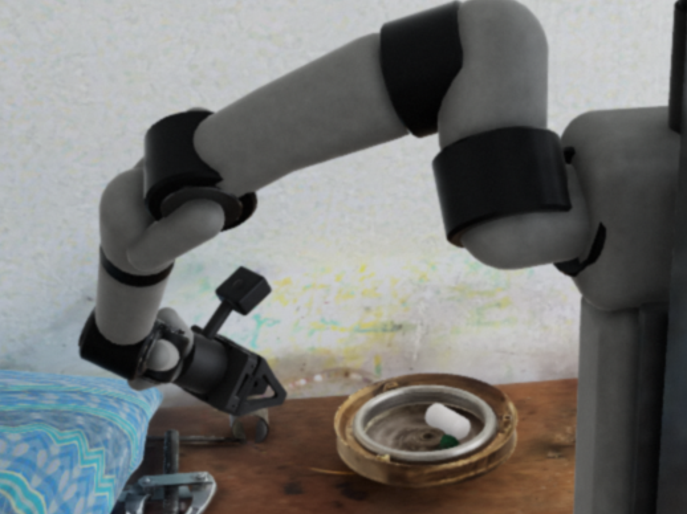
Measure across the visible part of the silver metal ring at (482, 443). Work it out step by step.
Actual size ≈ 16.6 cm
Opposite edges: (351, 425), (496, 425)
Size in pixels = 496 − 351 = 145 px
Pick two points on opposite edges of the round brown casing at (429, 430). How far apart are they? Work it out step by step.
Actual size ≈ 20.8 cm
Opposite edges: (335, 430), (515, 430)
Size in pixels = 515 − 335 = 180 px
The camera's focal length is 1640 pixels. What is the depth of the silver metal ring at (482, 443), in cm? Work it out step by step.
Depth = focal length × actual size ÷ size in pixels = 1640 × 16.6 ÷ 145 = 187.8 cm
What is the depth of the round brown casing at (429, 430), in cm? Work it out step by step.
Depth = focal length × actual size ÷ size in pixels = 1640 × 20.8 ÷ 180 = 189.5 cm
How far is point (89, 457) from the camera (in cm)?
177.7
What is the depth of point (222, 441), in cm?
194.5
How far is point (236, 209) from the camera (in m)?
1.296
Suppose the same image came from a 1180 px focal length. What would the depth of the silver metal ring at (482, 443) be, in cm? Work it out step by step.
Depth = focal length × actual size ÷ size in pixels = 1180 × 16.6 ÷ 145 = 135.1 cm
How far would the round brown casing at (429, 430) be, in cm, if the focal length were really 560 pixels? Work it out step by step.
Depth = focal length × actual size ÷ size in pixels = 560 × 20.8 ÷ 180 = 64.7 cm
